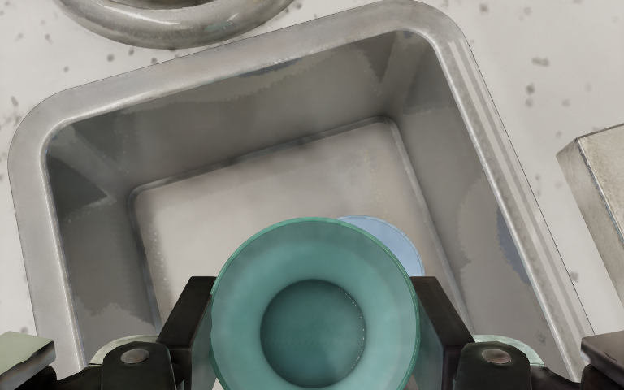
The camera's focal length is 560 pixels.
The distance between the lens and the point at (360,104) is 275 millimeters.
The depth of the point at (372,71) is 251 millimeters.
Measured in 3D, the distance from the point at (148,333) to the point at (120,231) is 48 millimeters.
